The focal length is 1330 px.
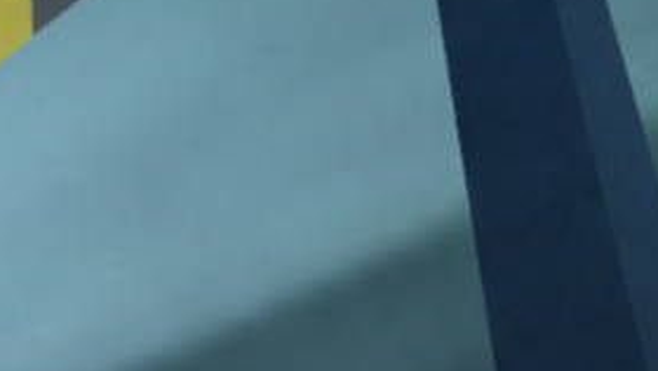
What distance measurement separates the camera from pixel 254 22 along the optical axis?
3.008 feet

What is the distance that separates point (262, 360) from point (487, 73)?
845 millimetres

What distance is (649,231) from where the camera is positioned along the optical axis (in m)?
0.39

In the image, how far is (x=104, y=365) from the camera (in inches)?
48.74

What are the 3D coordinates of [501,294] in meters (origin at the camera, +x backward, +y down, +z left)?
(-0.380, 0.030, -0.048)

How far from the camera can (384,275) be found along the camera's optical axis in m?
1.15

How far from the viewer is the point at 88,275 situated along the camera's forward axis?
1132 millimetres

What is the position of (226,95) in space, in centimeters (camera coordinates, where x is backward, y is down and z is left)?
(-97.1, -6.6, 7.5)

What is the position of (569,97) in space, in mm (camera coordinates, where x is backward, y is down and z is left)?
(-399, -26, -71)

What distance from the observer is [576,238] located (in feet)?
1.22

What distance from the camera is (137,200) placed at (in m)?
1.06

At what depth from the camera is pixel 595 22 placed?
0.45 meters

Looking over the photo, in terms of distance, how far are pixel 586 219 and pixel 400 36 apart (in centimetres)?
57.4

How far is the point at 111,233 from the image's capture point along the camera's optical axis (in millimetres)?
1089

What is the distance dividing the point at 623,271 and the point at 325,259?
776 millimetres

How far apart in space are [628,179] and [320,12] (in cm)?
53.8
